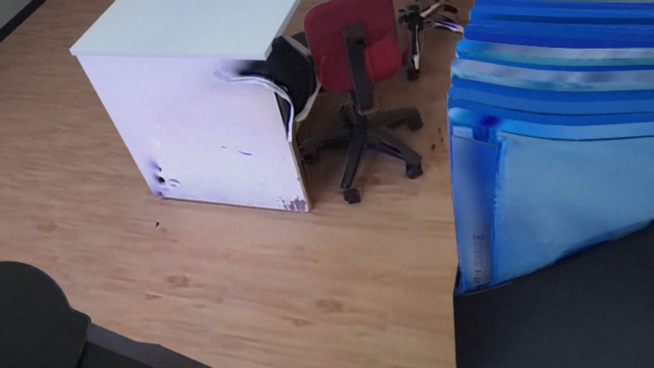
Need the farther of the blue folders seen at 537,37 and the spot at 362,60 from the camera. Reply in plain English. The spot at 362,60.
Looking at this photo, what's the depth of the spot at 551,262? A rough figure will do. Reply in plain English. Maybe 40 cm.
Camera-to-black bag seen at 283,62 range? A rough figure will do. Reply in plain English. The camera is 191 cm from the black bag seen at 283,62.
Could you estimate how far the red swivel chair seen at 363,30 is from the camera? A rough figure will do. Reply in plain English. The depth is 189 cm.
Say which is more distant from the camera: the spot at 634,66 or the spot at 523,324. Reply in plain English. The farther one is the spot at 523,324.
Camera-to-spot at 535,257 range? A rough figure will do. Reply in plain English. It's about 40 cm away.
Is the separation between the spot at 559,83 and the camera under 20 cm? no
